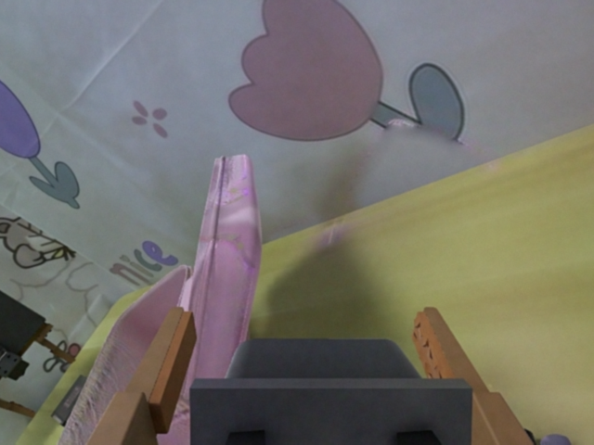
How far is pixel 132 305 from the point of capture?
401mm

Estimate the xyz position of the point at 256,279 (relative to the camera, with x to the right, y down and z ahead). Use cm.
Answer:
(-2.1, 2.9, 19.2)

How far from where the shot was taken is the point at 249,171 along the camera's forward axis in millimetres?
285

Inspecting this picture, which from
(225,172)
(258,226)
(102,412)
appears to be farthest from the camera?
(102,412)

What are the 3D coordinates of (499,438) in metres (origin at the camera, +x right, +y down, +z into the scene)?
(0.043, 0.046, 0.081)

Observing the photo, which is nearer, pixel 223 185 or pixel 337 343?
pixel 337 343

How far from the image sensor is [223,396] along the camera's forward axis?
0.119ft

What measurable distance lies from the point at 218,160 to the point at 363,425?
0.985 feet

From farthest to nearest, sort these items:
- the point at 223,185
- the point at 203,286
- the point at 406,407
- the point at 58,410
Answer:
the point at 58,410 → the point at 223,185 → the point at 203,286 → the point at 406,407

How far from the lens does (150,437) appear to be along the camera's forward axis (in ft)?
0.310

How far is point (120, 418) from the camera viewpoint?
0.276 feet

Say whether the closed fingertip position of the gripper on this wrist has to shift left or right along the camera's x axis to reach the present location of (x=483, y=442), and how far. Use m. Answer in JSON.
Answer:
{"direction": "right", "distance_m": 0.040}

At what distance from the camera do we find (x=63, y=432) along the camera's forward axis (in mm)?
293

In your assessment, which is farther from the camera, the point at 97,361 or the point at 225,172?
the point at 97,361

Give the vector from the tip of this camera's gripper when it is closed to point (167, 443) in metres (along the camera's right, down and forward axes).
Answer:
(-0.084, 0.106, 0.113)

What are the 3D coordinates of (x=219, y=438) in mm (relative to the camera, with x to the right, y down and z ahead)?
(-7, 21, 36)

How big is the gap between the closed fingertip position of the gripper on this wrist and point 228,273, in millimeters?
69

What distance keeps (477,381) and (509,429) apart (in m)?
0.017

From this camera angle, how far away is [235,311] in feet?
0.631

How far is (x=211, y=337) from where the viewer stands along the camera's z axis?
19.8cm

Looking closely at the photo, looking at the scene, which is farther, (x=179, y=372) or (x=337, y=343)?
(x=179, y=372)

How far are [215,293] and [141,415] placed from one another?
0.099 m

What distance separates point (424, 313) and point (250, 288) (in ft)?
0.307

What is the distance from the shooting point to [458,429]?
3.7 centimetres

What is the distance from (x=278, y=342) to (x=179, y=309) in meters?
0.080

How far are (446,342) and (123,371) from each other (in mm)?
357

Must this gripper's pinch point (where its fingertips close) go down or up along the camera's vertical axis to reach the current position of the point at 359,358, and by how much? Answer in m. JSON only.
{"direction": "up", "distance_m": 0.017}
